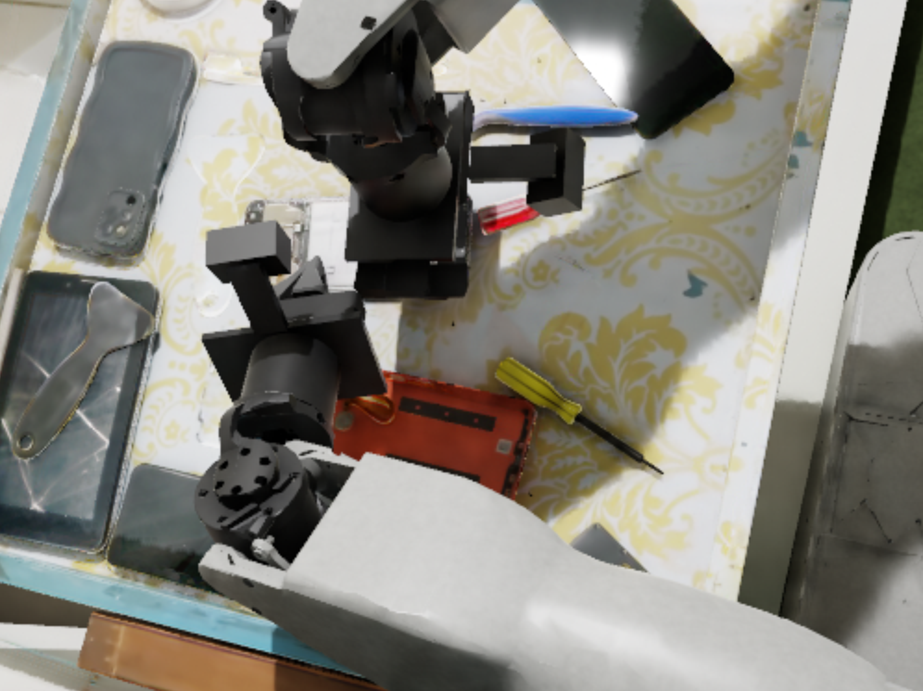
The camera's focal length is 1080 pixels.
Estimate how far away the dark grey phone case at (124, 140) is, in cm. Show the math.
True size ≈ 17.1 cm
Endpoints: (89, 253), (155, 42)
Apparent size = √((155 - 89)² + (253 - 42)²) = 221 px
Distance = focal length × true size / apparent size = 1080 × 17.1 / 221 = 83.6 cm
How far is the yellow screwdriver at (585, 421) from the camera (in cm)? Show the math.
True size ≈ 12.4 cm
Endpoints: (499, 364), (663, 474)
Apparent size = √((663 - 499)² + (474 - 364)²) = 197 px
Distance = focal length × true size / apparent size = 1080 × 12.4 / 197 = 68.0 cm
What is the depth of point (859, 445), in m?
1.020
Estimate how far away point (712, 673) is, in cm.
47.7
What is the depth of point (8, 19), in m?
1.482
